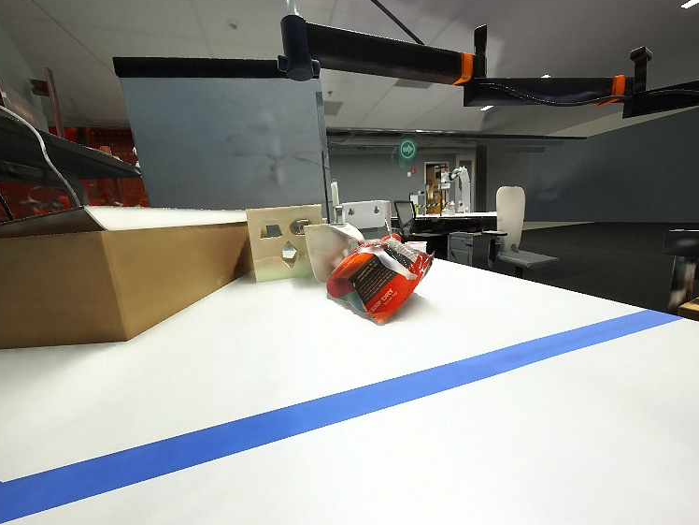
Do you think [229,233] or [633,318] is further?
[229,233]

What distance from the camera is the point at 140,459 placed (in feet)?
0.418

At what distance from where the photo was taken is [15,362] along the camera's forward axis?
240 mm

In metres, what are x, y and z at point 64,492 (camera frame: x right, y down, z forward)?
(-0.134, 0.109, 0.114)

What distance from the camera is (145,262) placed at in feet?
0.969

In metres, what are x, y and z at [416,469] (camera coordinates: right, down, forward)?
(0.031, 0.096, 0.113)

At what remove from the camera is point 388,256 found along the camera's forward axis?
30.7cm

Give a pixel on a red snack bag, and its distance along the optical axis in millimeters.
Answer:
[380,272], 301 millimeters

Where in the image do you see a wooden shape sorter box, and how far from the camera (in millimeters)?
(267, 262), 477 millimeters

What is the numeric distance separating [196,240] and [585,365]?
0.484 m

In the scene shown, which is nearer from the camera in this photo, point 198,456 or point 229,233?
point 198,456

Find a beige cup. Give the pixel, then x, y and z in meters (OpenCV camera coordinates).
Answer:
[324, 261], at (-0.042, -0.001, 0.422)

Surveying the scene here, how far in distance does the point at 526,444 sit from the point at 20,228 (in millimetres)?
505

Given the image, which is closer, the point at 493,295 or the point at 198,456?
the point at 198,456

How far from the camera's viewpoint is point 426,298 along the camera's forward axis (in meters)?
0.325

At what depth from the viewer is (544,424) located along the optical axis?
0.131 metres

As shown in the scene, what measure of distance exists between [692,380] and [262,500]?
25.9cm

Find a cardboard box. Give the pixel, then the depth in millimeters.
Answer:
(137, 284), 283 millimeters

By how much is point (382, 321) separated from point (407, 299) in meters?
0.073

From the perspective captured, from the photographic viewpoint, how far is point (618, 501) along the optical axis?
0.096 meters

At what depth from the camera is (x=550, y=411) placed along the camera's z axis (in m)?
0.139
